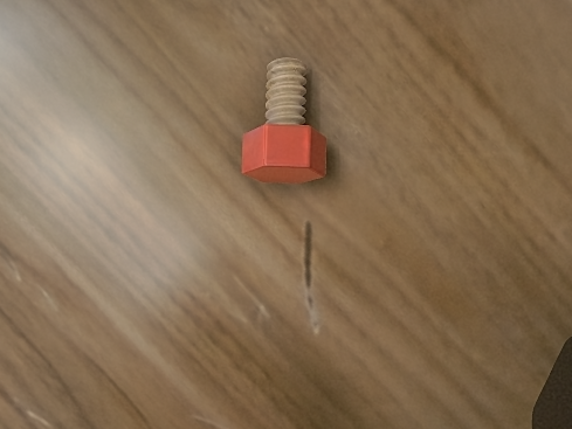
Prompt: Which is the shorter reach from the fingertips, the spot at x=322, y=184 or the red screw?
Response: The red screw

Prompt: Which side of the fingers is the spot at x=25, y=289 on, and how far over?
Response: Left by 7 centimetres

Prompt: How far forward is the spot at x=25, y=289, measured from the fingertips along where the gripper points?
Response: 9 centimetres

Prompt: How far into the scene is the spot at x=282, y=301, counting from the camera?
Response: 20 centimetres

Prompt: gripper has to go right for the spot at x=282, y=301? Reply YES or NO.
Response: YES

